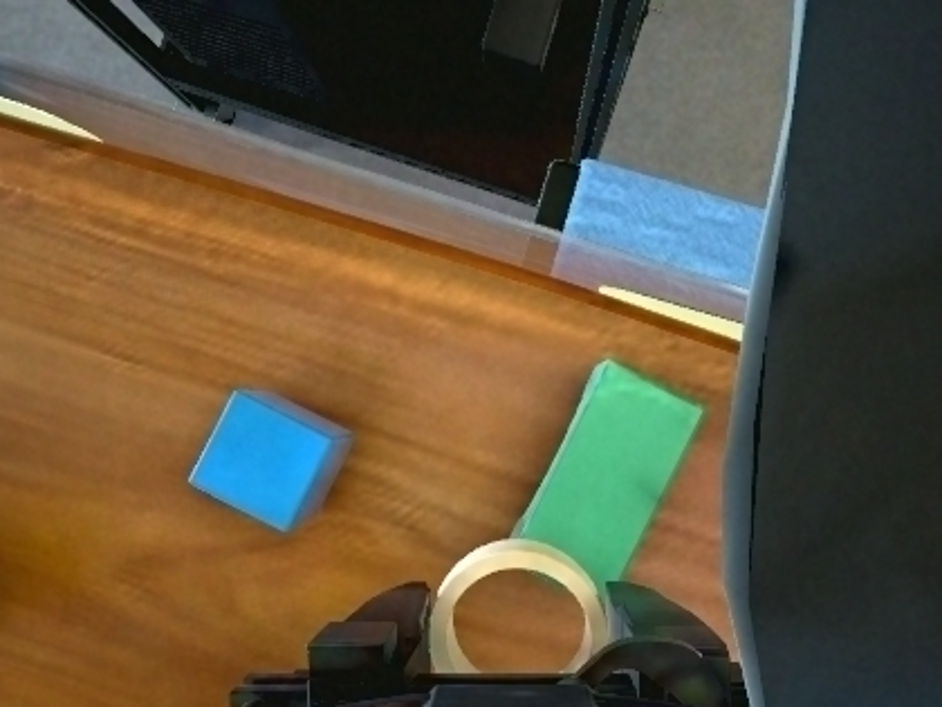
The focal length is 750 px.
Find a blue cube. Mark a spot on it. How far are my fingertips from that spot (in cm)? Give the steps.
Where the fingertips would meet: at (518, 638), depth: about 17.9 cm
Blue cube: at (276, 445), depth: about 20.2 cm
Forward = object depth - fingertip depth = 20.2 - 17.9 = 2.3 cm
Right of the fingertips: about -6.5 cm
Down from the fingertips: about -4.5 cm
Distance = sqrt(forward^2 + right^2 + down^2) = sqrt(2.3^2 + (-6.5)^2 + (-4.5)^2) = 8.2 cm
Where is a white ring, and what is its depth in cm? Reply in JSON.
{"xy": [483, 564], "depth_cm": 16.9}
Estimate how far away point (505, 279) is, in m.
0.23
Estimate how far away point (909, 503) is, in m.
0.03
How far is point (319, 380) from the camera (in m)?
0.23
